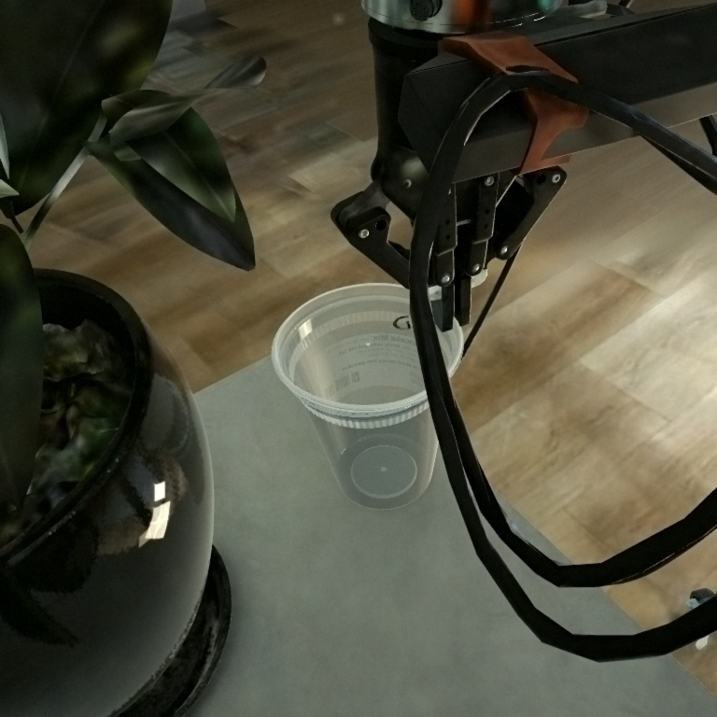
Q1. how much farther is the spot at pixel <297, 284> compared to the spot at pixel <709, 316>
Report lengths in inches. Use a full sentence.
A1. The front-to-back separation from the spot at pixel <709, 316> back to the spot at pixel <297, 284> is 9.2 inches.

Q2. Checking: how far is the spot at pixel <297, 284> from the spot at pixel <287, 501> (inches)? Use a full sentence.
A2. The distance of the spot at pixel <297, 284> from the spot at pixel <287, 501> is about 50.1 inches.

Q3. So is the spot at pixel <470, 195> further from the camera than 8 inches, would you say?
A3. Yes

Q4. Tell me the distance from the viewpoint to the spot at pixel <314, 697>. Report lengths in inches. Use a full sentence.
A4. The estimated depth of the spot at pixel <314, 697> from the camera is 17.0 inches.

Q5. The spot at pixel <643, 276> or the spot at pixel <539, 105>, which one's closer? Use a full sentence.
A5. Comparing how far the spot at pixel <539, 105> and the spot at pixel <643, 276> are from the camera, the nearer is the spot at pixel <539, 105>.

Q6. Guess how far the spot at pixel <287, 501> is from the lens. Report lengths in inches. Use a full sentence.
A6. The camera sees the spot at pixel <287, 501> at a depth of 21.3 inches.

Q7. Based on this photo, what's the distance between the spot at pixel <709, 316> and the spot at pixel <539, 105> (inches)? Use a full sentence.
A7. The distance of the spot at pixel <709, 316> from the spot at pixel <539, 105> is about 59.0 inches.

